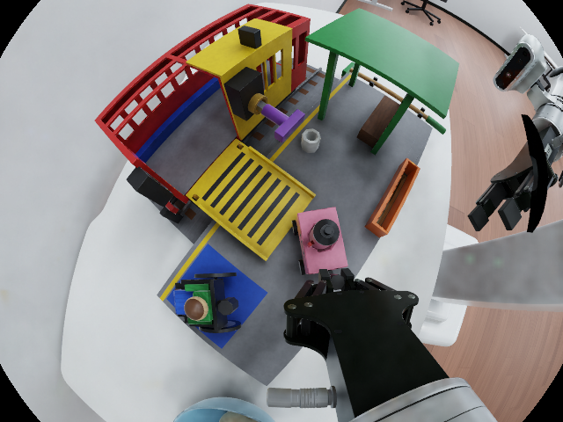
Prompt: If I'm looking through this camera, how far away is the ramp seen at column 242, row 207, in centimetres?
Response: I'd say 25.3cm.

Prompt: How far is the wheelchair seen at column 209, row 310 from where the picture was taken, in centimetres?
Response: The camera is 17.3cm from the wheelchair seen at column 209, row 310.

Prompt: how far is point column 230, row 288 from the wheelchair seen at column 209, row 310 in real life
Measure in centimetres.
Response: 6.6cm or so.

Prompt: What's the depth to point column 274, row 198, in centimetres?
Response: Approximately 25.8cm.

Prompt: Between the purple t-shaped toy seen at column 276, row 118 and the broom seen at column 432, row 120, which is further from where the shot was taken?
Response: The broom sits farther back.

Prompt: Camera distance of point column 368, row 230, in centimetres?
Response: Close to 25.4cm.

